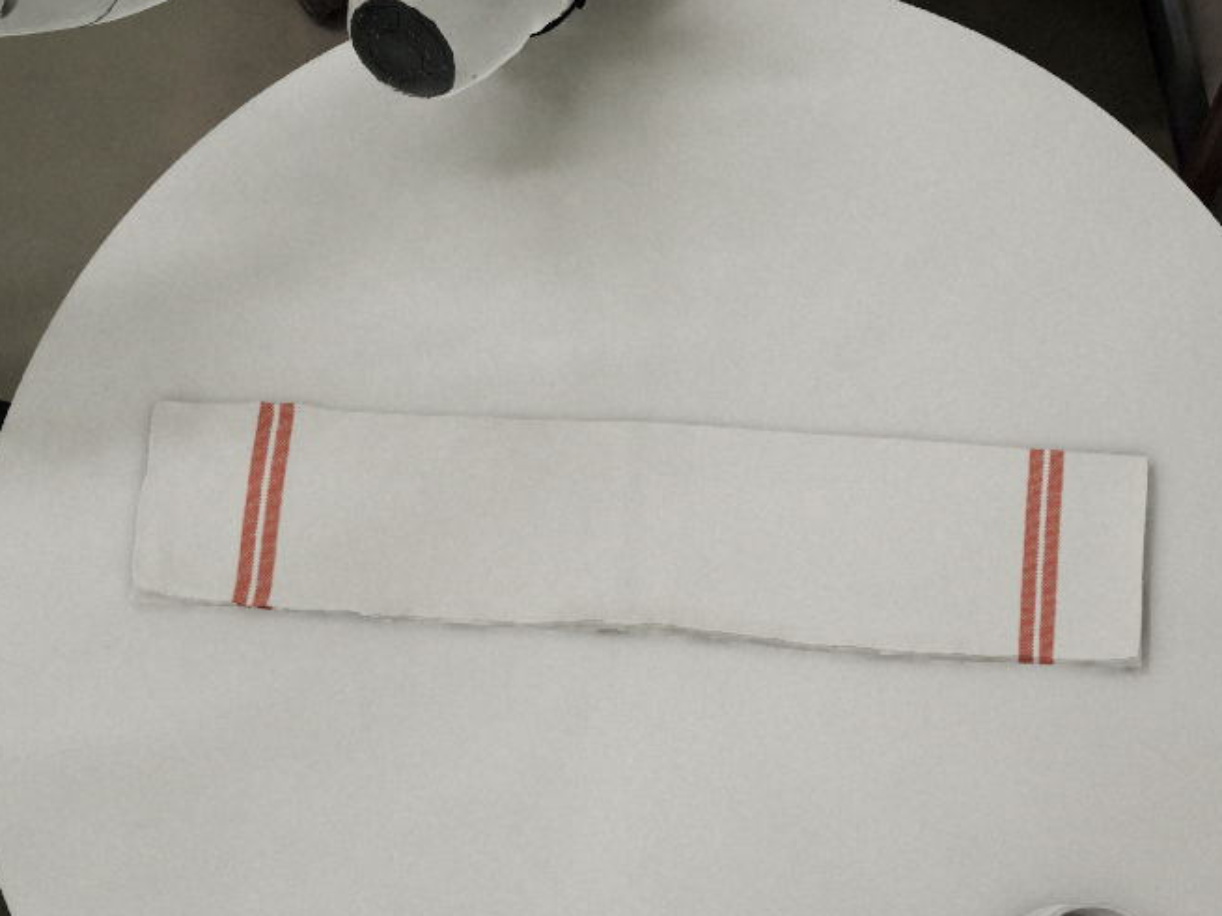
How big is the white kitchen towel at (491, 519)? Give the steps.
Physical size ≈ 65.7 cm
Opposite edges: (140, 496), (1143, 564)
Size in the image = sqrt((1143 - 140)^2 + (564 - 496)^2) = 1005 px
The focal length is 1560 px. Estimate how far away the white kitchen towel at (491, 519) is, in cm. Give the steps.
Distance = focal length * physical size / size in the image = 1560 * 65.7 / 1005 = 102.0 cm
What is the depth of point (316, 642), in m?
1.014
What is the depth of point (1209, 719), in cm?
97.9
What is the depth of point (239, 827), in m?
0.984
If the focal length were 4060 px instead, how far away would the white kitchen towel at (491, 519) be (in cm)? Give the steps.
Distance = focal length * physical size / size in the image = 4060 * 65.7 / 1005 = 265.4 cm
